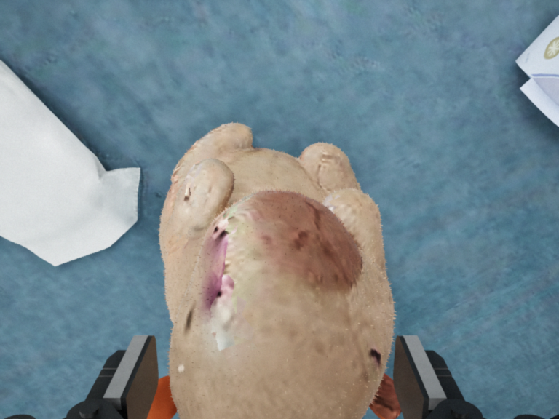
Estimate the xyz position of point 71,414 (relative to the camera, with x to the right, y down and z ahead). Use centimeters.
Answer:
(-5.6, 5.6, 14.3)

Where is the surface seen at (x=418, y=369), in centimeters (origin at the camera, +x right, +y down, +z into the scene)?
(4.3, 5.0, 16.5)

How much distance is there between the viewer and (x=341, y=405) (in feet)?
0.618

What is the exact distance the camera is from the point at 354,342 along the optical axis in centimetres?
19.2

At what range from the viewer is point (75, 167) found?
0.362m

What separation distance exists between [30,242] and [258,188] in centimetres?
20.3

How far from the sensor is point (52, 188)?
36.0 centimetres

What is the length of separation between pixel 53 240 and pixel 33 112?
0.104 meters

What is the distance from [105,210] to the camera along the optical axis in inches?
15.54

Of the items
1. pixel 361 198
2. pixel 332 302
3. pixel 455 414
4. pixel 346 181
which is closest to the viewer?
pixel 455 414

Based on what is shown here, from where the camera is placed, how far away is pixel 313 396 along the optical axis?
183mm

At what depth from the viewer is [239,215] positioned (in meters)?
0.200

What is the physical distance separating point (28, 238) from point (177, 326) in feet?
0.743

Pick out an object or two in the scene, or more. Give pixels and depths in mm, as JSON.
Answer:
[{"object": "brown capybara plush", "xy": [250, 327], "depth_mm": 184}]

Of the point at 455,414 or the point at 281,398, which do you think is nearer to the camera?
the point at 455,414

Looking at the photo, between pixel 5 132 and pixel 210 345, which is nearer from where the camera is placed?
pixel 210 345

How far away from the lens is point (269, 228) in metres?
0.191

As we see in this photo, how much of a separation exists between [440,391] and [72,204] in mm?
297
